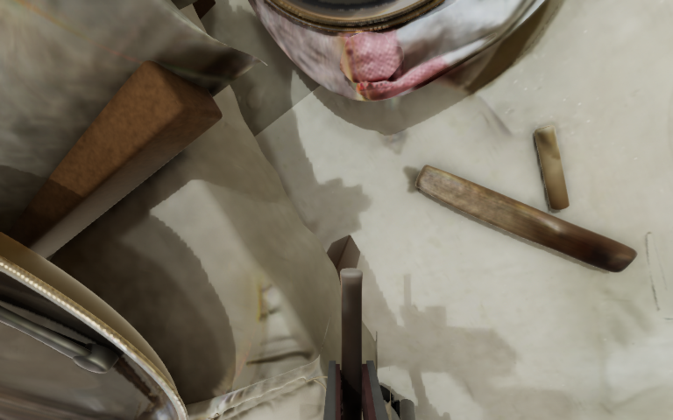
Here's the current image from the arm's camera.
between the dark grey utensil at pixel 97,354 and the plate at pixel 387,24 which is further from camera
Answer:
plate
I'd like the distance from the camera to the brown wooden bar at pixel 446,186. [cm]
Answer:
33.2
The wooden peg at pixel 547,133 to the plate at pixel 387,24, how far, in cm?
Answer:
24.1
